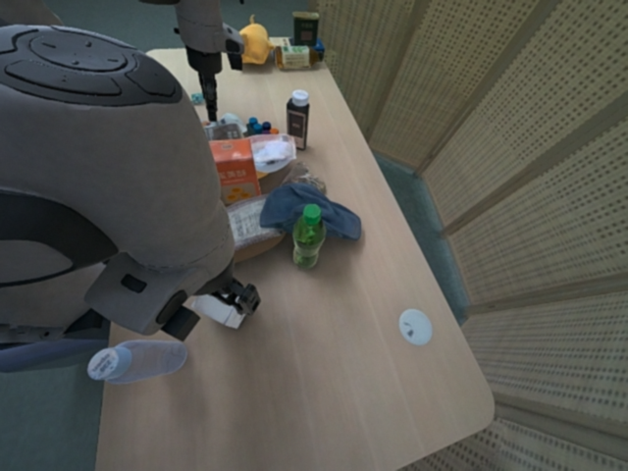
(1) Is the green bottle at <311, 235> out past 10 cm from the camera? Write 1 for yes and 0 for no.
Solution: 1
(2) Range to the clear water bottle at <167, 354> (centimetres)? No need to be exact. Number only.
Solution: 34
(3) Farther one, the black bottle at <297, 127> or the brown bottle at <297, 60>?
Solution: brown bottle
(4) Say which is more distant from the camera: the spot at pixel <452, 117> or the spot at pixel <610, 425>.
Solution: spot at pixel <452, 117>
